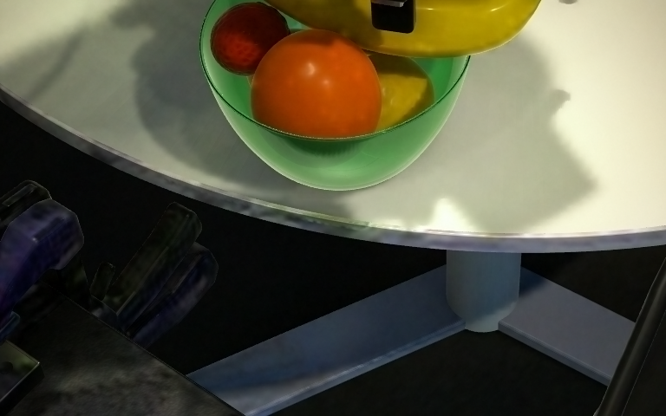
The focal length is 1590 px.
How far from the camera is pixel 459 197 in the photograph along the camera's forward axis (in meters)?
0.911

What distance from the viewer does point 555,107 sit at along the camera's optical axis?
95.0 cm

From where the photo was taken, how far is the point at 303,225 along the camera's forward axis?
916mm

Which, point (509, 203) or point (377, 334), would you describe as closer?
point (509, 203)

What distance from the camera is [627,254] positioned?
180.2 cm

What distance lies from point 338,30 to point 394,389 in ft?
2.937

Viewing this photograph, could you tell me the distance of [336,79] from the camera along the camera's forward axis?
0.834m

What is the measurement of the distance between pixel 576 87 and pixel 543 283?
2.660 feet

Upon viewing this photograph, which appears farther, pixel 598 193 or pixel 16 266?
pixel 598 193

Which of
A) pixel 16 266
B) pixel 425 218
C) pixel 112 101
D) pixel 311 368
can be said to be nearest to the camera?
pixel 16 266

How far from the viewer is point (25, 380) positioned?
792mm

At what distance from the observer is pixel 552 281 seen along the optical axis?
1.784 metres

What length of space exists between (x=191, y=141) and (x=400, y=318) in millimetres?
815

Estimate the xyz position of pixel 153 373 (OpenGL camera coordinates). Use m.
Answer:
(-0.090, -0.083, -0.803)

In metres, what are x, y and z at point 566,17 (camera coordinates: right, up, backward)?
(0.146, 0.119, -0.997)

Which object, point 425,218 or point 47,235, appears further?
point 425,218

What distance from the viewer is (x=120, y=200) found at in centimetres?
189.1

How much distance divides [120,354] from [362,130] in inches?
6.89

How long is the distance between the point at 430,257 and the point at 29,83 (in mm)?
892

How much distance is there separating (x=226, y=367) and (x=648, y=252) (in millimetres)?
496

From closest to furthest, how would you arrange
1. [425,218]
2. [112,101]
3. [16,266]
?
[16,266] < [425,218] < [112,101]

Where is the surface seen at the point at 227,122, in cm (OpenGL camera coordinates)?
(-6.3, 5.1, -95.6)

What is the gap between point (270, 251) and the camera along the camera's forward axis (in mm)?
1831
